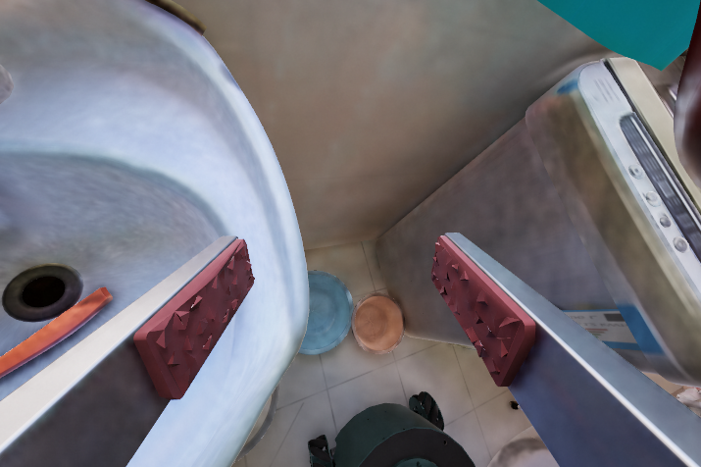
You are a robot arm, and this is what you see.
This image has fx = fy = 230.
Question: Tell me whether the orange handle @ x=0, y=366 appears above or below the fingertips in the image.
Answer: below

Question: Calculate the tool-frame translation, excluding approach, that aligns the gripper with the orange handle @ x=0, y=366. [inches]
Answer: left by 12.7in, down by 6.1in

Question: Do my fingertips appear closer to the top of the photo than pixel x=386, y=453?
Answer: yes

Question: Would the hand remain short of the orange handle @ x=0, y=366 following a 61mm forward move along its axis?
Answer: yes

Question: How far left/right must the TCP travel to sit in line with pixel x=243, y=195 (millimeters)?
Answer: left by 91mm

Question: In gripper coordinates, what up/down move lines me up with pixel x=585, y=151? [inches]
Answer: up by 0.8in

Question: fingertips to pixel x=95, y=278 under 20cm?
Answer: no

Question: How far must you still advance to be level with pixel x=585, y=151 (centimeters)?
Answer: 27.6cm

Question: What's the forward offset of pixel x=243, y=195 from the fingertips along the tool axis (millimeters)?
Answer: 143mm

